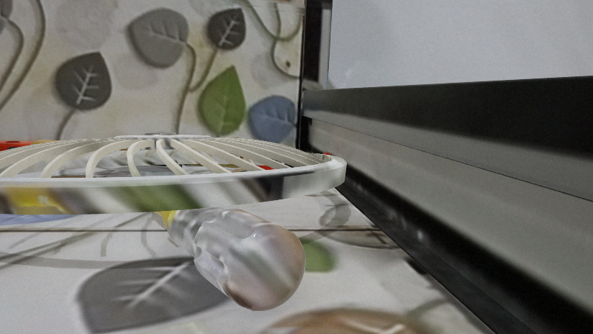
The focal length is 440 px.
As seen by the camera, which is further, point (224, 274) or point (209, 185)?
point (209, 185)

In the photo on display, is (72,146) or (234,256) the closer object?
(234,256)

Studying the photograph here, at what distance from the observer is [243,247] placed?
11.1 cm

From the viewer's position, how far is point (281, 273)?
117 mm

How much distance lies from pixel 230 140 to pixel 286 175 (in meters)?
0.063

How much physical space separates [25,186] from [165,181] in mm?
40

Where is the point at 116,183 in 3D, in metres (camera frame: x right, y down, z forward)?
(-0.055, 0.005, 0.138)

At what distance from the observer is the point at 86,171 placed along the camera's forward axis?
0.504 feet

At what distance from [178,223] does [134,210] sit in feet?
0.053

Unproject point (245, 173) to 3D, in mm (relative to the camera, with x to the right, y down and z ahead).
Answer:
(-18, 2, 156)

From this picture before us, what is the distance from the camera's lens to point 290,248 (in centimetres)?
11.7

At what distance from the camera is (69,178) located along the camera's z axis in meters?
0.142

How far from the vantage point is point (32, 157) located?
17.2cm

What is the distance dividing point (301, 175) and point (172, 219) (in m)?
0.049

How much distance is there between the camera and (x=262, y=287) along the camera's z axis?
114mm

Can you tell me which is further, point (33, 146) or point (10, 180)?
point (33, 146)

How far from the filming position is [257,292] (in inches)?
4.45
